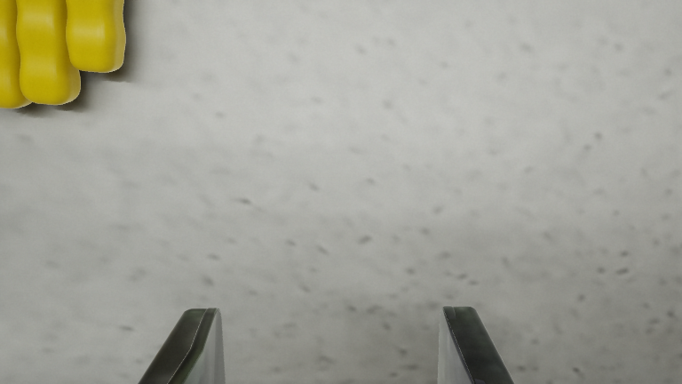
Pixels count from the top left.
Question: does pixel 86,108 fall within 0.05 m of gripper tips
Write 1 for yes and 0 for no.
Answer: 0

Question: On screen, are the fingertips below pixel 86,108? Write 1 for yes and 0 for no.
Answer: 1

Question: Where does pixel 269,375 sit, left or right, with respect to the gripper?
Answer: Left

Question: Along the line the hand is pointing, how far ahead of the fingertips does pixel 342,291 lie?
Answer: 51 mm

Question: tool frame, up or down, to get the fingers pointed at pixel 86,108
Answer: Up

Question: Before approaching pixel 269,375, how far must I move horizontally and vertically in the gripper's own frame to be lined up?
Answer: 19 mm left / 43 mm down

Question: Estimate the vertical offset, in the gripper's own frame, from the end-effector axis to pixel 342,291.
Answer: 15 mm down

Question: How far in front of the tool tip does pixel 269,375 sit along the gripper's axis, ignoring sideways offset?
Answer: 52 mm

